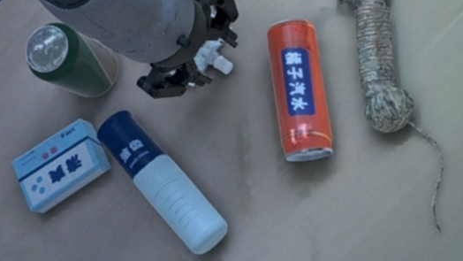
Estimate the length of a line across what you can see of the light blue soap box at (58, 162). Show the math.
Actual span ≈ 6.8 cm
Endpoints: (44, 140), (76, 191)
Span in pixels = √((76 − 44)² + (191 − 140)²) = 60 px
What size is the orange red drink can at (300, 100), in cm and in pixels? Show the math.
Actual span ≈ 15.0 cm
Endpoints: (288, 19), (309, 160)
Span in pixels = √((309 − 288)² + (160 − 19)²) = 143 px
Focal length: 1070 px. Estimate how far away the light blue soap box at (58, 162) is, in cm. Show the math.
Distance from the camera = focal length × actual span / span in pixels = 1070 × 6.8 / 60 = 121.3 cm
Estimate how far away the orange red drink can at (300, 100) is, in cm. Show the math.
Distance from the camera = focal length × actual span / span in pixels = 1070 × 15.0 / 143 = 112.2 cm
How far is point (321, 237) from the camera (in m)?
1.114
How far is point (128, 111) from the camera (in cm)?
119.9
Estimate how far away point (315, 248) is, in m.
1.113
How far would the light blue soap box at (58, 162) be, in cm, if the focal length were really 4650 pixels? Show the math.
Distance from the camera = focal length × actual span / span in pixels = 4650 × 6.8 / 60 = 527.0 cm
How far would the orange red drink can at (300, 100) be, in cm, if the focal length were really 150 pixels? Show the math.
Distance from the camera = focal length × actual span / span in pixels = 150 × 15.0 / 143 = 15.7 cm
